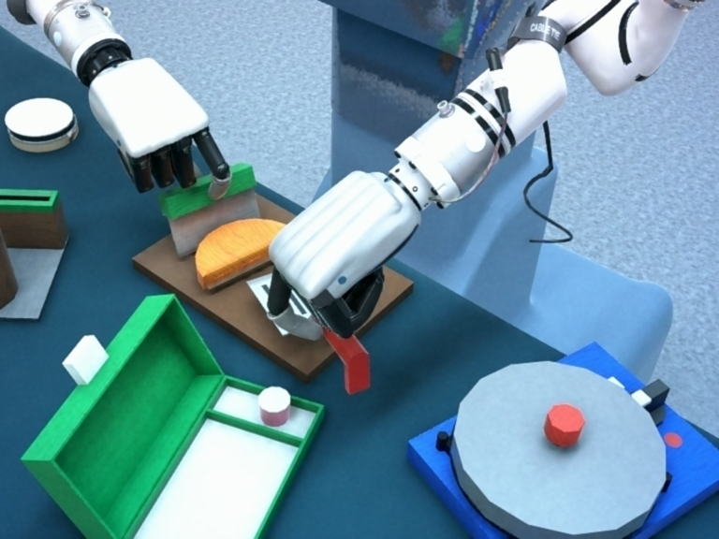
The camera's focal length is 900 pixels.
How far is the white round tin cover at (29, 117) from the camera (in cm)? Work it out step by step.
True size ~ 7.5 cm
Edge pixels: (5, 117), (72, 117)
Size in the image = 72 - 5 = 67 px
Depth = focal length * true size / size in the image = 900 * 7.5 / 67 = 100.7 cm
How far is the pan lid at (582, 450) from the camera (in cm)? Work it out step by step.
True size ~ 16.3 cm
Edge pixels: (451, 450), (665, 450)
Size in the image = 665 - 451 = 214 px
Depth = focal length * true size / size in the image = 900 * 16.3 / 214 = 68.6 cm
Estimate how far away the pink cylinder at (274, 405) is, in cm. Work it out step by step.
True size ~ 3.2 cm
Edge pixels: (274, 387), (274, 426)
Size in the image = 426 - 387 = 39 px
Depth = focal length * true size / size in the image = 900 * 3.2 / 39 = 73.8 cm
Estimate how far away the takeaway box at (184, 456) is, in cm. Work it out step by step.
True size ~ 19.2 cm
Edge pixels: (64, 367), (272, 521)
Size in the image = sqrt((272 - 64)**2 + (521 - 367)**2) = 259 px
Depth = focal length * true size / size in the image = 900 * 19.2 / 259 = 66.7 cm
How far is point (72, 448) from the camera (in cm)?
66.0
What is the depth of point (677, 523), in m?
0.701
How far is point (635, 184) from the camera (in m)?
2.264
